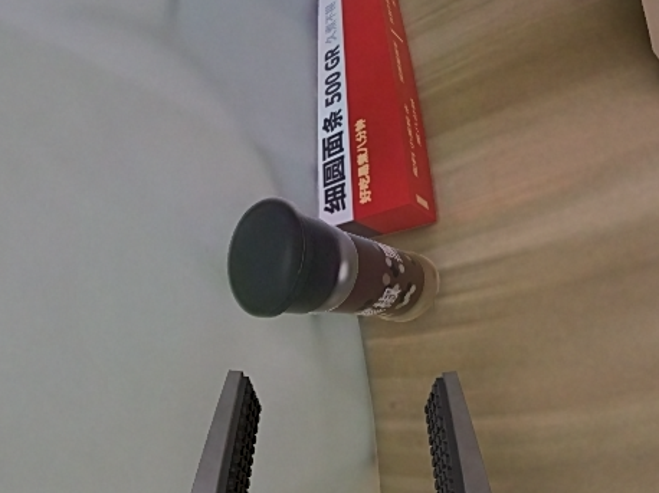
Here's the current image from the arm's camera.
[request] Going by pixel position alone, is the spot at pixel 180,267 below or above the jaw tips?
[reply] The spot at pixel 180,267 appears above the jaw tips in the frame.
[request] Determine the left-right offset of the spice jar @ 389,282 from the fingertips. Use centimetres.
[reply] It comes to 2.0 centimetres right.
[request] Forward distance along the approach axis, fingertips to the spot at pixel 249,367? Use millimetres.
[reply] Approx. 28 millimetres.
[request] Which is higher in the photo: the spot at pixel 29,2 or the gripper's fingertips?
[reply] The spot at pixel 29,2 is higher in the photo.
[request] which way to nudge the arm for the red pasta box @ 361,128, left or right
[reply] My answer: right.
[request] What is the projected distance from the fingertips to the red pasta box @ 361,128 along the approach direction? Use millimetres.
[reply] 146 millimetres along the approach axis.
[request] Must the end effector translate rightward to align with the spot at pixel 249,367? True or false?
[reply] False
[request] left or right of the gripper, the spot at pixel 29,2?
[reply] Looks like left.
